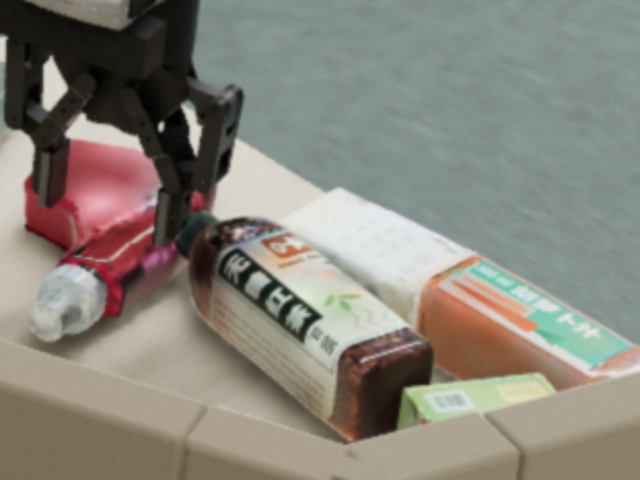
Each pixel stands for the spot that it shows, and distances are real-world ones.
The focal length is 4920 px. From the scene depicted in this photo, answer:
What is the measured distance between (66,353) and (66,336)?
1.7 cm

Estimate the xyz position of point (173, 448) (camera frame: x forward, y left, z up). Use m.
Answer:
(0.996, 0.030, -0.042)

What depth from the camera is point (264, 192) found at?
9.623 ft

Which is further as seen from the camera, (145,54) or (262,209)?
(262,209)

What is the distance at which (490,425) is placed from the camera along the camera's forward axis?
3.321 ft

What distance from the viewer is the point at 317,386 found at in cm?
271.9

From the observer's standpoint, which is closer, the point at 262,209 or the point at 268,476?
the point at 268,476

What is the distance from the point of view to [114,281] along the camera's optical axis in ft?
9.124

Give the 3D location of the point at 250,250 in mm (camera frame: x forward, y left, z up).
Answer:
(2768, 39, -6)

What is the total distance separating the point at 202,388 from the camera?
9.024 feet

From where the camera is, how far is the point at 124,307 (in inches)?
110.17

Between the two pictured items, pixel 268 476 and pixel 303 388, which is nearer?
pixel 268 476

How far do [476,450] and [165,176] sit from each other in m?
1.734

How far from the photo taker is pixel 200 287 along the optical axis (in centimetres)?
278.8

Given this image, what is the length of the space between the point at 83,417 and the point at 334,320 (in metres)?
1.718

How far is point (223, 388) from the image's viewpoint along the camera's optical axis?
2753 mm

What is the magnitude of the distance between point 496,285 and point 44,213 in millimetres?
275
